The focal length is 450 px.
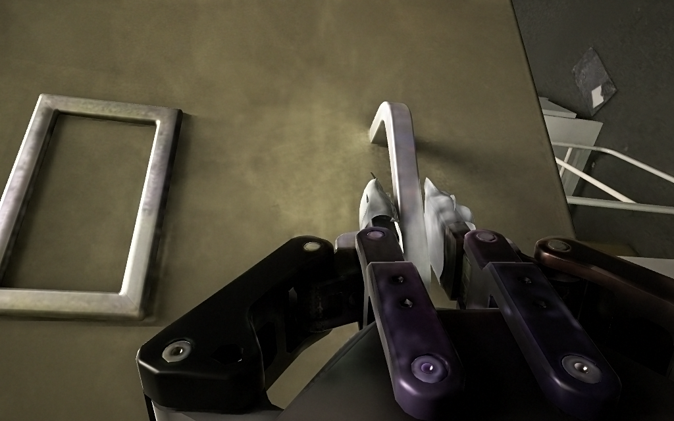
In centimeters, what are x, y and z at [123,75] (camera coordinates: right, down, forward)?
(-9.4, -5.9, 19.6)

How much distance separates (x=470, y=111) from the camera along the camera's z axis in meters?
0.229

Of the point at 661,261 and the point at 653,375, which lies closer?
the point at 653,375

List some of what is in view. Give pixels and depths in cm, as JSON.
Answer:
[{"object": "plastic bag", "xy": [592, 71], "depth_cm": 164.1}]

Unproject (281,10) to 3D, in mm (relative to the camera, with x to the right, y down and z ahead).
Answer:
(-29, -104, 233)

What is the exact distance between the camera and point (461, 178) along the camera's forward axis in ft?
0.685

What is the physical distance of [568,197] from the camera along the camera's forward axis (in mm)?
954

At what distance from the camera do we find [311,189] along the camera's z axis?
0.190 m

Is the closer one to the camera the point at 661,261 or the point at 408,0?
the point at 408,0

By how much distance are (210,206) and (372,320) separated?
0.096m

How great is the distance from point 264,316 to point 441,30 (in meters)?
0.210

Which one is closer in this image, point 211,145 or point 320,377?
point 320,377

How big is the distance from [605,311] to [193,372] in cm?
10.4

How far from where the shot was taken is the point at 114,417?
0.139 metres

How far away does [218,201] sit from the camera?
0.587ft

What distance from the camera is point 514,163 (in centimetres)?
21.9

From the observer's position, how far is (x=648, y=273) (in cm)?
10.9

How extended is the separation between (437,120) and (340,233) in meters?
0.082
